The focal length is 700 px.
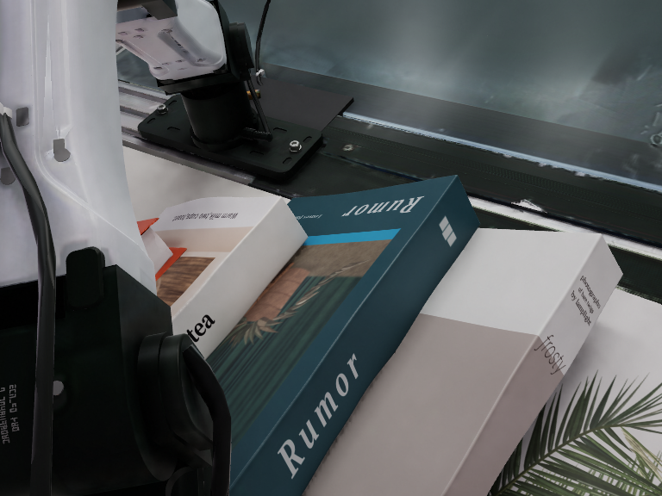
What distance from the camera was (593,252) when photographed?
41.9cm

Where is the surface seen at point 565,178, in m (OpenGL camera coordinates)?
(0.201, 0.060, -0.605)

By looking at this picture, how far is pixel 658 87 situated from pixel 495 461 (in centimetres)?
47.7

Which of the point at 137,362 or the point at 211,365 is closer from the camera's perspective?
the point at 137,362

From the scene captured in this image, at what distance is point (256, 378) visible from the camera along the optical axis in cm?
40.6

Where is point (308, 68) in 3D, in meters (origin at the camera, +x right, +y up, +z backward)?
(-0.026, 0.205, -0.804)

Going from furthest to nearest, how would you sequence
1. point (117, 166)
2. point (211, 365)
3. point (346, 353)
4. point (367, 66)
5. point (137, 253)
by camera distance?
1. point (367, 66)
2. point (211, 365)
3. point (346, 353)
4. point (117, 166)
5. point (137, 253)

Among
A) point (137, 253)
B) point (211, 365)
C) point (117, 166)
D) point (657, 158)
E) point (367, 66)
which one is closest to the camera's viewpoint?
point (137, 253)

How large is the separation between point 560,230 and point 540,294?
17.9cm

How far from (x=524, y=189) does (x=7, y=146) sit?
18.37 inches

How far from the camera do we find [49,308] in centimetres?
18.3

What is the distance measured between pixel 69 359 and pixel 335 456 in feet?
0.678

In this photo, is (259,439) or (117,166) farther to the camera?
(259,439)

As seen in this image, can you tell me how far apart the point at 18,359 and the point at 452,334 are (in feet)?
0.865

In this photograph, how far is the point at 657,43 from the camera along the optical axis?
0.732 metres

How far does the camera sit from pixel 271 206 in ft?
1.620

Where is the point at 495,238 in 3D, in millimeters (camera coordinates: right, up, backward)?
(110, 7, -473)

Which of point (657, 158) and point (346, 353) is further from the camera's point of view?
point (657, 158)

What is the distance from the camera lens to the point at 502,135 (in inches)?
26.19

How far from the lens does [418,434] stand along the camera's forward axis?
0.370 metres

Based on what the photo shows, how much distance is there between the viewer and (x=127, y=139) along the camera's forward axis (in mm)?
762

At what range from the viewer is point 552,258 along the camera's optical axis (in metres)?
0.428

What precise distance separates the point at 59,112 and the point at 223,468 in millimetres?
133
